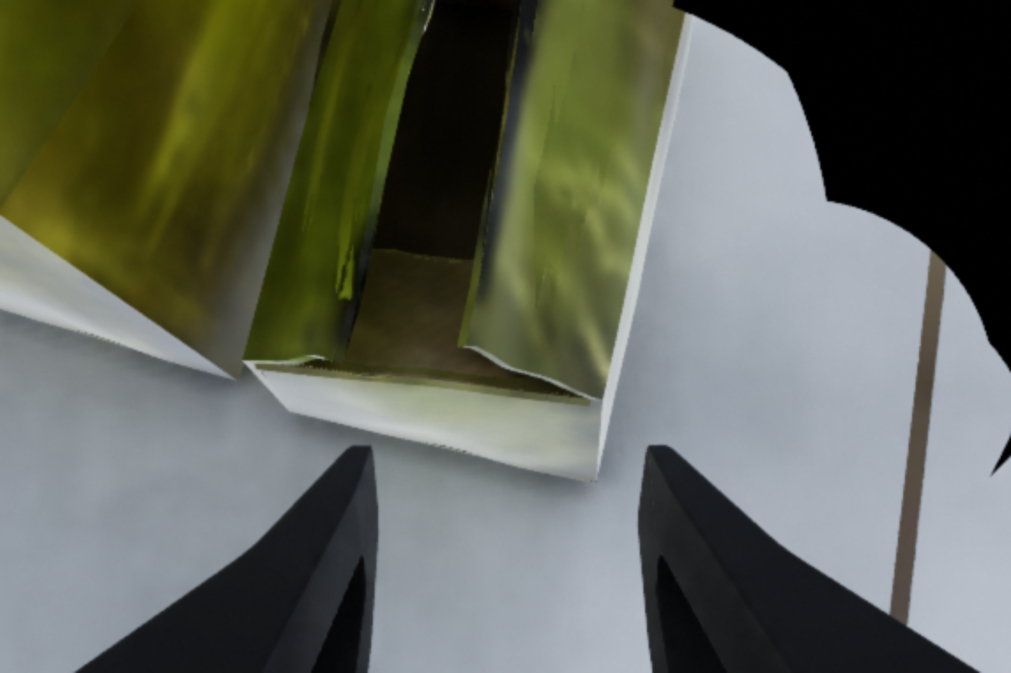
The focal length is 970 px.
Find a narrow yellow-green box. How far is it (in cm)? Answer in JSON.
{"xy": [508, 253], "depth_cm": 18.7}
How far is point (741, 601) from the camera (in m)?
0.09
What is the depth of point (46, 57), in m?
0.17
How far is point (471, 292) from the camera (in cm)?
18.1
